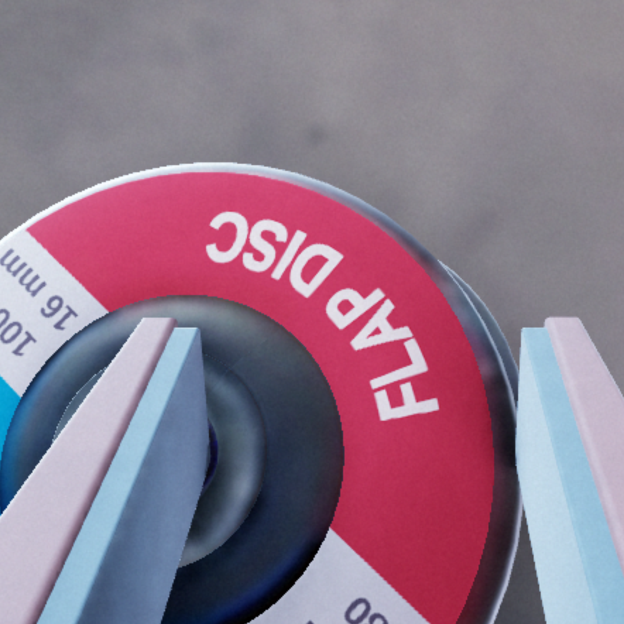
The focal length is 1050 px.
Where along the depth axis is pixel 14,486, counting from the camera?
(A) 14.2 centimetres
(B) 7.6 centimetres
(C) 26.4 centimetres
A
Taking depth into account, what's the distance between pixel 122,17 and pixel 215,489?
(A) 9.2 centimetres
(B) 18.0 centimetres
B
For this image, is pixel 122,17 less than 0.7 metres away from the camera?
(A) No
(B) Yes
B
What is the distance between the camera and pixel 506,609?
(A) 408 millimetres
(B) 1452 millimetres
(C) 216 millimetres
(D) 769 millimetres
C
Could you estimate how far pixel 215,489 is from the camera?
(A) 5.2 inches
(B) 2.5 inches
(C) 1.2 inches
A
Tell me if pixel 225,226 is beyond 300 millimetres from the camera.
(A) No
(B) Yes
A
